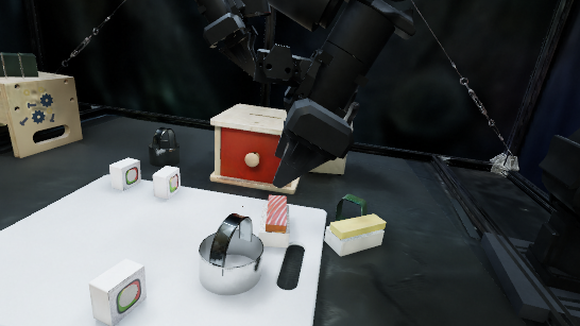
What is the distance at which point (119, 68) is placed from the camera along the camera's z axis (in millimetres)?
841

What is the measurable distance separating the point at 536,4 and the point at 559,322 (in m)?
0.646

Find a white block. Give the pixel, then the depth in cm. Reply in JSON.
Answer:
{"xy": [129, 277], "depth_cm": 27.3}

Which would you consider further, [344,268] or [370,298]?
[344,268]

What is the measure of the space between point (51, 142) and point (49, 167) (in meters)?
0.094

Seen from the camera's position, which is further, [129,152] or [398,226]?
[129,152]

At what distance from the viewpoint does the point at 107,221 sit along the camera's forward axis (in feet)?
1.340

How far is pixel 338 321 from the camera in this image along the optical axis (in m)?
0.302

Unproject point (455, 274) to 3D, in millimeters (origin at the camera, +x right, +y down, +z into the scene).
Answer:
(202, 136, 381)

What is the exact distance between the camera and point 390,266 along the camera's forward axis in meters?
0.385

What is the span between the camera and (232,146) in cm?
53.3

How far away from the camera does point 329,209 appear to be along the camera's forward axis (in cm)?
50.2

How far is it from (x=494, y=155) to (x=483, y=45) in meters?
0.266

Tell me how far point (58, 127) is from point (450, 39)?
89.2 cm

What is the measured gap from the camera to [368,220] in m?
0.418

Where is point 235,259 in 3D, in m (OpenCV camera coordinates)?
(-0.061, 0.109, 0.362)

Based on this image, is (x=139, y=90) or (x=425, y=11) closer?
(x=425, y=11)

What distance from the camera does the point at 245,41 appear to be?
1.778 feet
